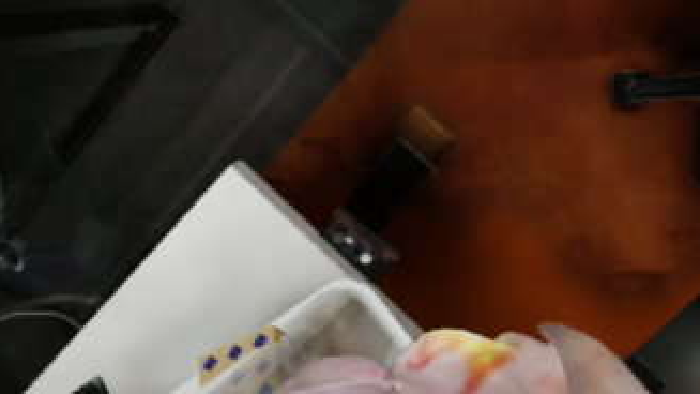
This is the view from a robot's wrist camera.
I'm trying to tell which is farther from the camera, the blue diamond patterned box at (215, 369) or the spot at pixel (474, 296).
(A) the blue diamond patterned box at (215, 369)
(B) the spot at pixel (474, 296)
B
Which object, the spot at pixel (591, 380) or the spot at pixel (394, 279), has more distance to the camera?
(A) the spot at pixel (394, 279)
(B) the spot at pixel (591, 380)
A
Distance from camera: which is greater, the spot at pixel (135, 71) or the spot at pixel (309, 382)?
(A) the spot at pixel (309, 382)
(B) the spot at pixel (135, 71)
B
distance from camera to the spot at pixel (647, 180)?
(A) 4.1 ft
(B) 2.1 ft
A
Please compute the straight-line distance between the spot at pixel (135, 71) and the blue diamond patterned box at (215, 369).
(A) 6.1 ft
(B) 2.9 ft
B
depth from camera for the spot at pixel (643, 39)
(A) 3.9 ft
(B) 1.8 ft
A
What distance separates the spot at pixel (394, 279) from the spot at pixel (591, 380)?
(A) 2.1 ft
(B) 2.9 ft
B
